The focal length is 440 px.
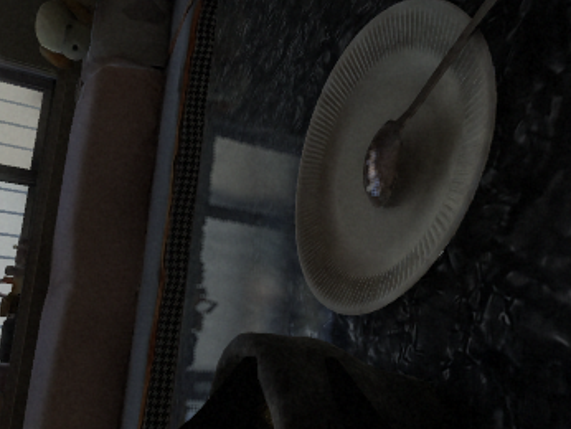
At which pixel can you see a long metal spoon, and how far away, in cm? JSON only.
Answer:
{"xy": [378, 190], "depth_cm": 25.1}

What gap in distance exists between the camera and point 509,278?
18.1 cm

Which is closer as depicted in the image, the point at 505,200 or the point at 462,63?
the point at 505,200

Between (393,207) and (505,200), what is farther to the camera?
(393,207)

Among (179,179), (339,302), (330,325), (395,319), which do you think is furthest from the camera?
(179,179)

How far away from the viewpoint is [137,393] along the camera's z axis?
4.298 feet

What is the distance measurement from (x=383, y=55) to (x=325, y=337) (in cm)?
18.8

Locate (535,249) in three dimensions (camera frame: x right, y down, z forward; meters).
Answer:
(0.098, 0.015, 0.173)

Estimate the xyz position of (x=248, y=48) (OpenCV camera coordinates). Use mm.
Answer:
(-50, -217, 604)

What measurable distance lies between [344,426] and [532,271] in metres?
0.134

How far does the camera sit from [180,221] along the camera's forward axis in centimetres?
135.0

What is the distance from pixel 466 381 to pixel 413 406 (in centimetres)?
3.0

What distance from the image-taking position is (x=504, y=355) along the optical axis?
0.175 m

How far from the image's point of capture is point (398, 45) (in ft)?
0.885

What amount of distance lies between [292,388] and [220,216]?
18.14 inches

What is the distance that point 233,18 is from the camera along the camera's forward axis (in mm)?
710

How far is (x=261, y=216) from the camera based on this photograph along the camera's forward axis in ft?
1.482

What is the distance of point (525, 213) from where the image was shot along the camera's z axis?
0.593 ft
